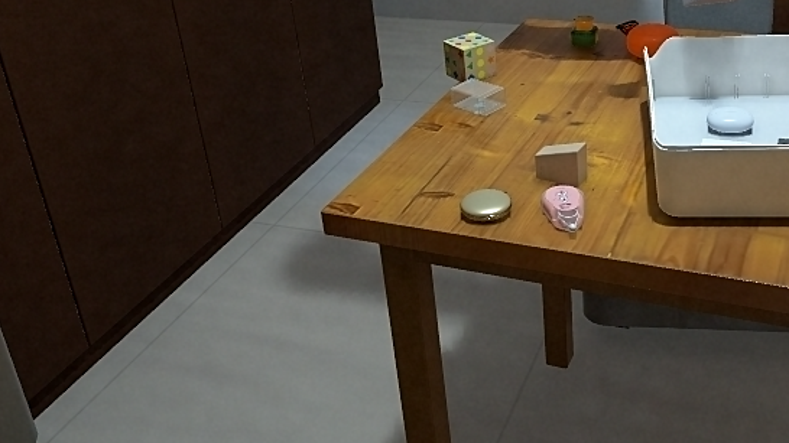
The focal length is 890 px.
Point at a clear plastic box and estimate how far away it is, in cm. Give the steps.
Pixel: (486, 98)
Opposite edges: (450, 89), (505, 105)
Size in pixels = sqrt((505 - 450)^2 + (105 - 89)^2) = 57 px
Actual size: about 7.8 cm
Depth = focal length * actual size / size in pixels = 890 * 7.8 / 57 = 121.8 cm
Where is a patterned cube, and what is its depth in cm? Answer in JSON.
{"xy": [466, 61], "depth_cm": 129.2}
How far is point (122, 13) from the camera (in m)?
1.803
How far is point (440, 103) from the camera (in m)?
1.253
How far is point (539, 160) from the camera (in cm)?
102.3
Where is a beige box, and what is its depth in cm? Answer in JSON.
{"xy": [551, 163], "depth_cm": 101.6}
